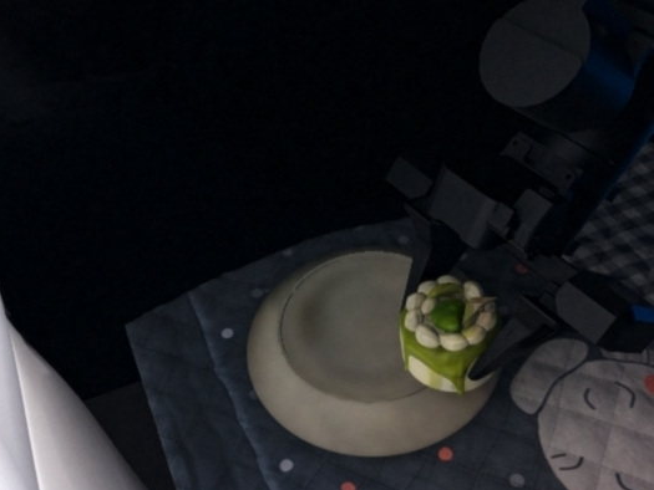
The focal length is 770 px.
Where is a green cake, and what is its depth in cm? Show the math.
Location: (456, 320)
Endpoints: (442, 390), (456, 278)
Span in the image = sqrt((456 - 442)^2 + (390 - 278)^2) = 113 px
Real span: about 7.4 cm
Distance from the camera = focal length * real span / span in the image = 770 * 7.4 / 113 = 50.4 cm
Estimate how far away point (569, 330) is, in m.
0.439
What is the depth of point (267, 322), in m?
0.608
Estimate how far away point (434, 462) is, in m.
0.525
